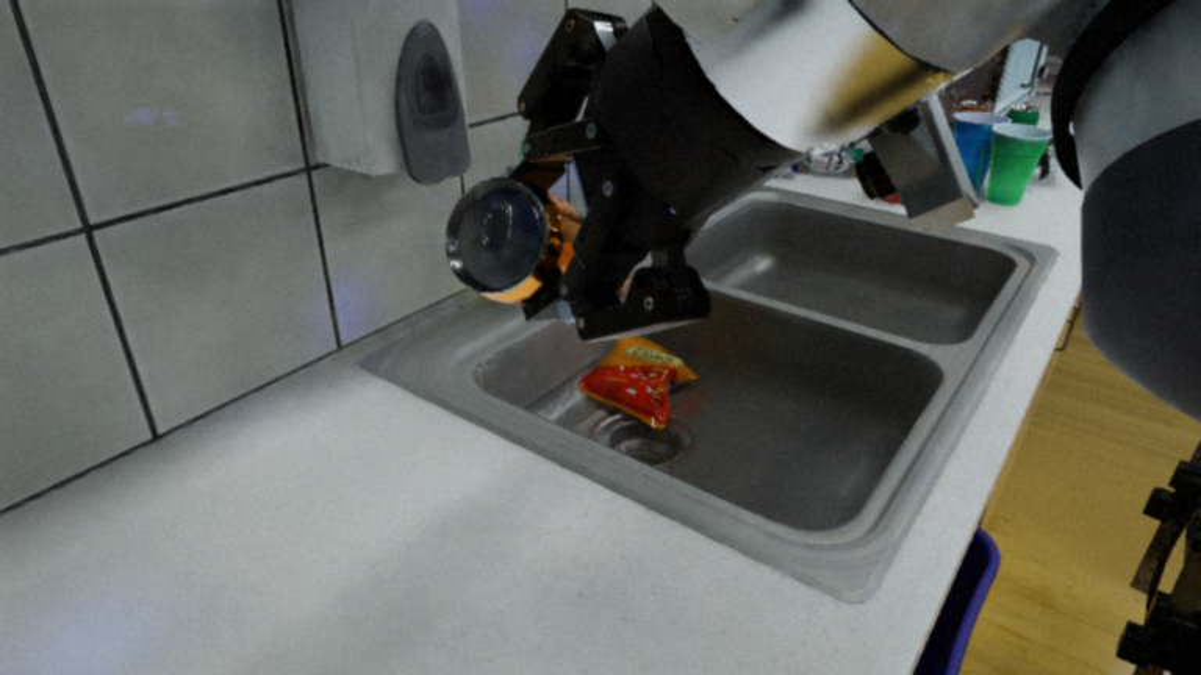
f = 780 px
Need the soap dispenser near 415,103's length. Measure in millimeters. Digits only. 138
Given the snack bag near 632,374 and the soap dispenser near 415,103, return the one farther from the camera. snack bag
